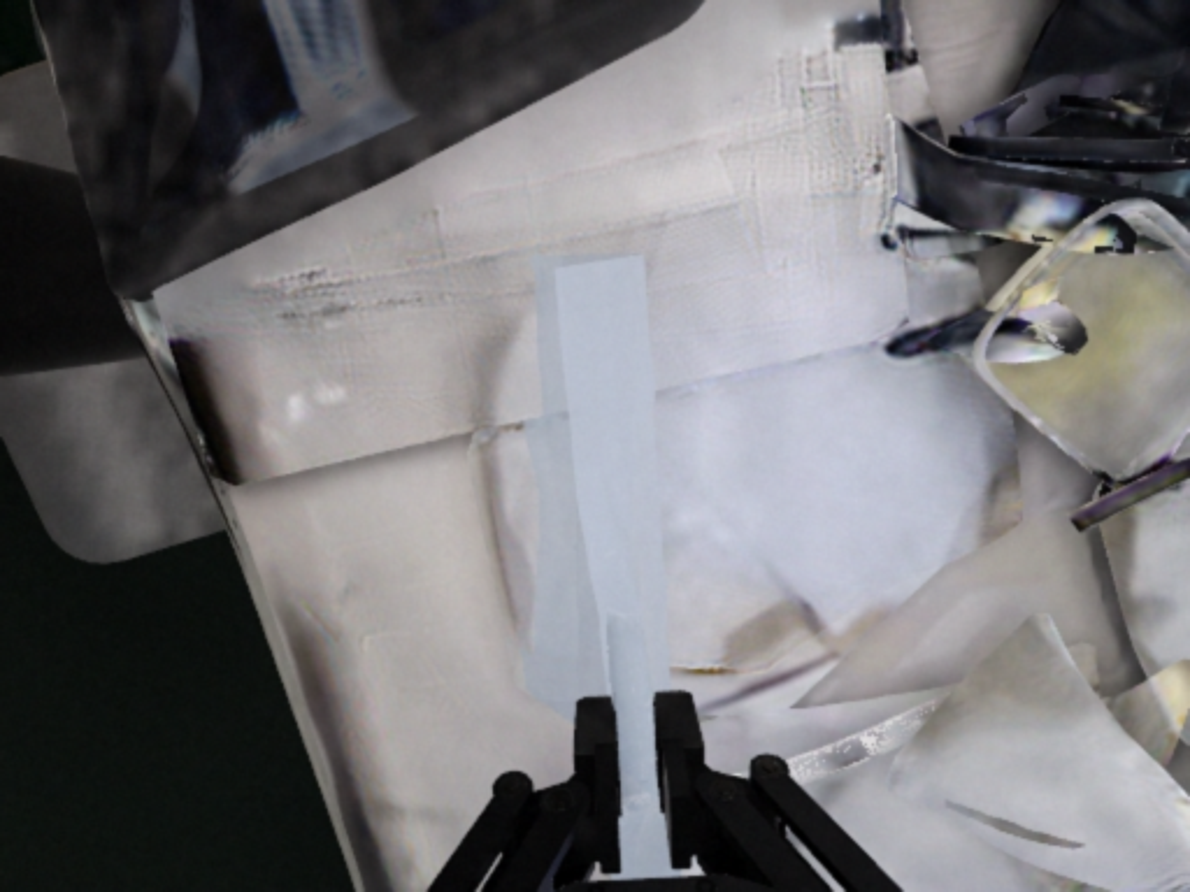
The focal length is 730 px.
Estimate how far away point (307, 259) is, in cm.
28.8
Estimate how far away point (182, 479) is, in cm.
75.7
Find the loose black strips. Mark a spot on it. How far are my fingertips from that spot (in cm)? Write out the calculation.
Where the fingertips would meet: pixel (633, 705), depth: about 16.7 cm
Loose black strips: pixel (1047, 198), depth: about 27.1 cm
Forward = object depth - fingertip depth = 27.1 - 16.7 = 10.4 cm
Right of the fingertips: about 15.9 cm
Down from the fingertips: about -15.1 cm
Total distance = sqrt(forward^2 + right^2 + down^2) = sqrt(10.4^2 + 15.9^2 + (-15.1)^2) = 24.3 cm
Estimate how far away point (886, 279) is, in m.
0.290
